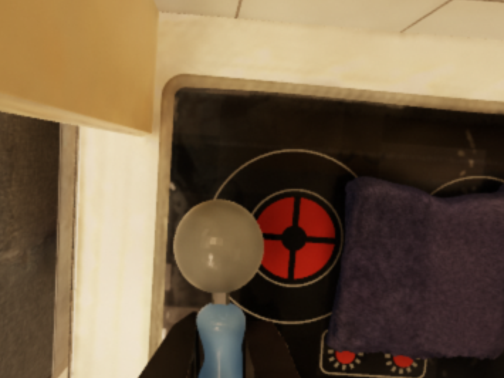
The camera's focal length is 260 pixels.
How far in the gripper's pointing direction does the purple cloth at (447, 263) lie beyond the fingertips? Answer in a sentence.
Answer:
Depth-wise, along the approach, the purple cloth at (447, 263) lies in front of the fingers by 1.6 inches.
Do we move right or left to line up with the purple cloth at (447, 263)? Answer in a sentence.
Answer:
Relative to the end effector, the purple cloth at (447, 263) falls on the right.
